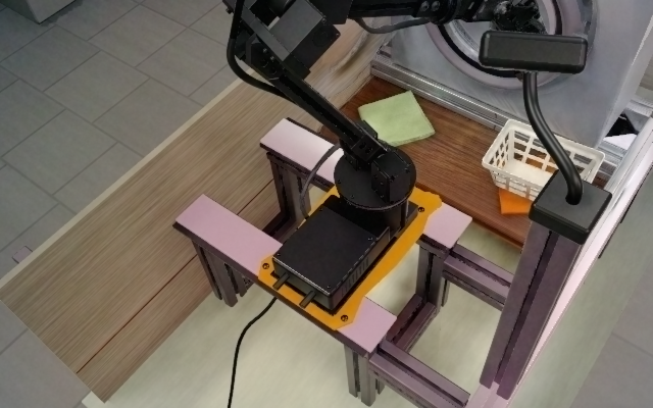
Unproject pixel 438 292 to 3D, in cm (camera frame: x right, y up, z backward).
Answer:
(16.4, -12.9, -92.6)

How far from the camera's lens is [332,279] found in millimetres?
714

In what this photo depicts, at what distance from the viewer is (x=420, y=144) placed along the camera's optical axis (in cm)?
103.7

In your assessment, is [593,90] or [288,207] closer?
[593,90]

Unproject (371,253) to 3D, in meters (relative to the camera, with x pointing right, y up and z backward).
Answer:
(0.054, -0.058, -0.747)

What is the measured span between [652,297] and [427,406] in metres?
1.31

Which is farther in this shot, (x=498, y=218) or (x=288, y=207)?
(x=288, y=207)

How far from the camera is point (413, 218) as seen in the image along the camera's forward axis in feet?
2.70

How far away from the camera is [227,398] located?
36.87 inches

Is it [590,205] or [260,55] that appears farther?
[260,55]

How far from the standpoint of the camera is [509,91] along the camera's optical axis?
0.98 m

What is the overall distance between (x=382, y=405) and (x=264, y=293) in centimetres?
26.3

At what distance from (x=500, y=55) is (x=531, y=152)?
1.837 feet

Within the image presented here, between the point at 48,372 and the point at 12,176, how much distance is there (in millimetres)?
798

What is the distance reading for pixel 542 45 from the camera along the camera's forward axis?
48.0 centimetres

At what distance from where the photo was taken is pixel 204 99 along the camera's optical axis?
94.54 inches

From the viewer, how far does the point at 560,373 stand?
0.92 meters

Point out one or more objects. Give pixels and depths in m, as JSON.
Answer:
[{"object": "orange cloth", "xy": [511, 199], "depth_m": 0.951}, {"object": "white plastic basket", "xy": [517, 177], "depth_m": 0.894}]
